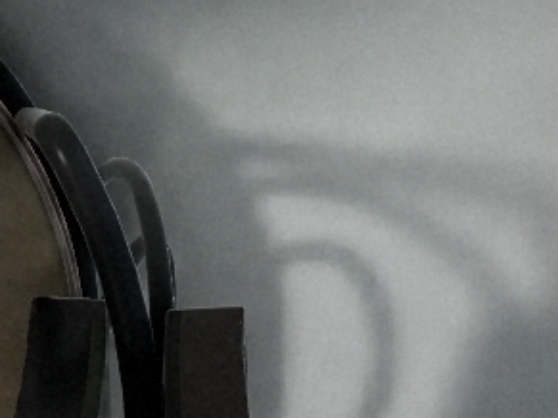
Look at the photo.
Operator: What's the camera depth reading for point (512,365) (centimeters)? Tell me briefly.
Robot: Estimated at 23.4 cm.
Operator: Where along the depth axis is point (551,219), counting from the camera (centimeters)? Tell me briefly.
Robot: It's 23.4 cm away.
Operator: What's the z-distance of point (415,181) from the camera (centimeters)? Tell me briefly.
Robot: Approximately 23.3 cm.
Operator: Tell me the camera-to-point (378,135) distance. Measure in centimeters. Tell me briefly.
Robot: Close to 23.3 cm.
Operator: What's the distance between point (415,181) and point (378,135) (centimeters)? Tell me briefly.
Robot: 0.8 cm or so.
